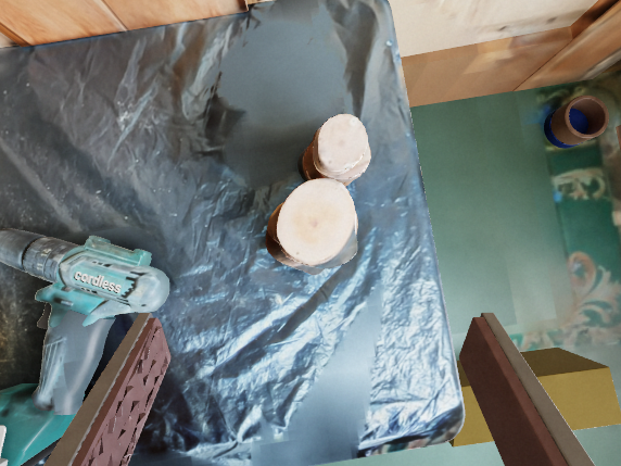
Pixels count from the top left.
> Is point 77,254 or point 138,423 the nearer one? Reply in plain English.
point 138,423
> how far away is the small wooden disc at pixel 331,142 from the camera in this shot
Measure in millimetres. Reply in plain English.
329 millimetres or so.
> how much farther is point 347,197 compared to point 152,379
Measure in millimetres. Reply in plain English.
246 millimetres behind.
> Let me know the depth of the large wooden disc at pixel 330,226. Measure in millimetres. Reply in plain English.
Somewhere near 345 millimetres.
